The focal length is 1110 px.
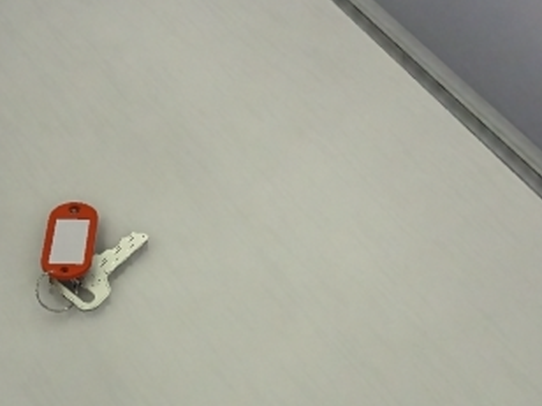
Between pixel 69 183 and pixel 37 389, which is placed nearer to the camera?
pixel 37 389

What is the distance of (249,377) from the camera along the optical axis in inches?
18.11

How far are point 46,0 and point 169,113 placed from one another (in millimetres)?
106

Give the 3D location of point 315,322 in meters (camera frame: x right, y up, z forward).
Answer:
(0.019, -0.052, 0.483)

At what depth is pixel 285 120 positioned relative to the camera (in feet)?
1.855

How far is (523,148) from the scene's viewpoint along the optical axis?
2.035 feet

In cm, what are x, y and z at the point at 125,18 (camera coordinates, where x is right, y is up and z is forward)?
(-7.8, 10.0, 60.3)

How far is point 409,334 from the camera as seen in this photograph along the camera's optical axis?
48.5 centimetres

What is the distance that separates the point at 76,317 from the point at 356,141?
174mm

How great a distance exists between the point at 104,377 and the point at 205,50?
21.1cm

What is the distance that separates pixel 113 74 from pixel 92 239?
0.386 feet

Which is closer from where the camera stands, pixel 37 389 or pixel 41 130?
pixel 37 389

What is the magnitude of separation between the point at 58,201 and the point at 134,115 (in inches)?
2.67

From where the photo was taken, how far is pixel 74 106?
1.815ft

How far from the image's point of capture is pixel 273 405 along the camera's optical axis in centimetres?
45.2

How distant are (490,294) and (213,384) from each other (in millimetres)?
137

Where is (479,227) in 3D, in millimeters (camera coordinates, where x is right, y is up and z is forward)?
(100, -12, 533)

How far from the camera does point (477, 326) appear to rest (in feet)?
1.616

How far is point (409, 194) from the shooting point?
0.542 m

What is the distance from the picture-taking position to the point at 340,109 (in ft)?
1.889
